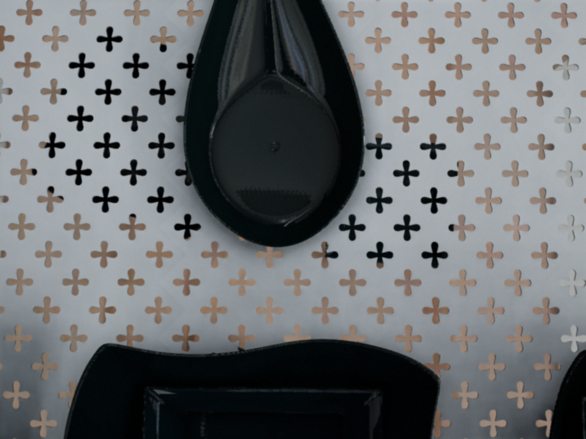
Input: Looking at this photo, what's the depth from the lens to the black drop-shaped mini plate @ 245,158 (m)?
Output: 0.195
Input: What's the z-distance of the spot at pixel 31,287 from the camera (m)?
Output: 0.192
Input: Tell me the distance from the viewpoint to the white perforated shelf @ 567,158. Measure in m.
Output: 0.197
